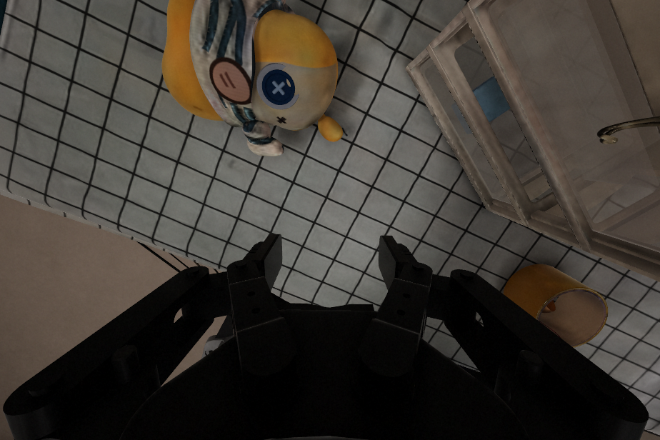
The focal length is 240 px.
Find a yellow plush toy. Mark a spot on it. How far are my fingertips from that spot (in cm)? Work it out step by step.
Where the fingertips would meet: at (330, 251), depth ≈ 15.0 cm
Yellow plush toy: at (244, 31), depth ≈ 18.2 cm
Ahead = object depth − fingertip depth = 18.2 − 15.0 = 3.2 cm
Right of the fingertips ≈ -6.5 cm
Down from the fingertips ≈ -16.0 cm
Straight-line distance = √(ahead² + right² + down²) = √(3.2² + (-6.5)² + (-16.0)²) = 17.6 cm
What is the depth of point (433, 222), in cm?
32.2
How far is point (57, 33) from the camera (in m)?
0.271
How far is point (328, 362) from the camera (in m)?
0.061
